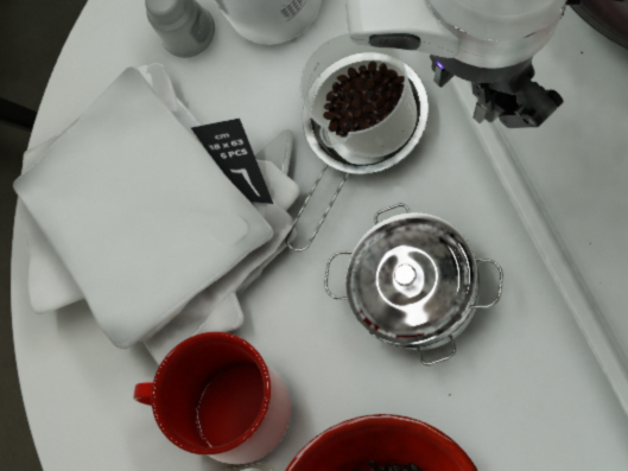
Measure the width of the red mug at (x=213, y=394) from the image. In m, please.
~0.11 metres
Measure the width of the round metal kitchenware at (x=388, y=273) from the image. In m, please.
~0.10 metres
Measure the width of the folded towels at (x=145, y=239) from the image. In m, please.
~0.14 metres
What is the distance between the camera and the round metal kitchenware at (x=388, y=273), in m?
~1.33 metres
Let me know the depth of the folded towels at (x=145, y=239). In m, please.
~1.36 metres
